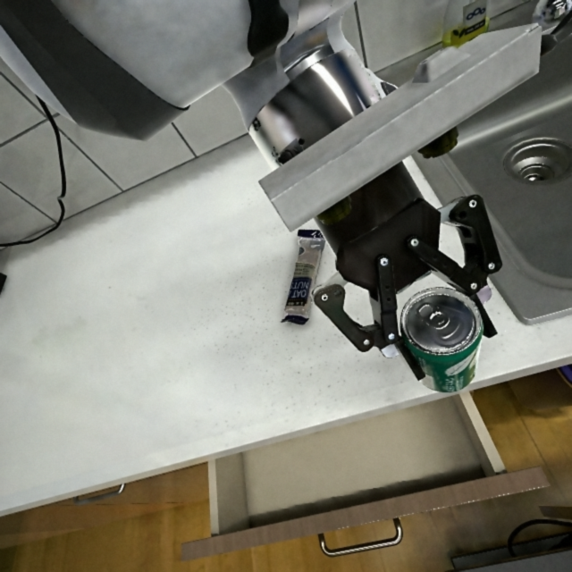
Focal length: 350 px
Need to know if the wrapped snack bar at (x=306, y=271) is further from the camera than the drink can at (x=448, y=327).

yes

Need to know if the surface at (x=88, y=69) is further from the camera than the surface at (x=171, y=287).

no

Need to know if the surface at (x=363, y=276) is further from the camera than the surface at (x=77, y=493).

no

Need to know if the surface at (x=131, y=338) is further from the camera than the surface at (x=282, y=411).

yes

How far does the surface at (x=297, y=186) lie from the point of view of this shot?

153mm

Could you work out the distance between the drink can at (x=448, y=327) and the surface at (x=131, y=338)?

516mm

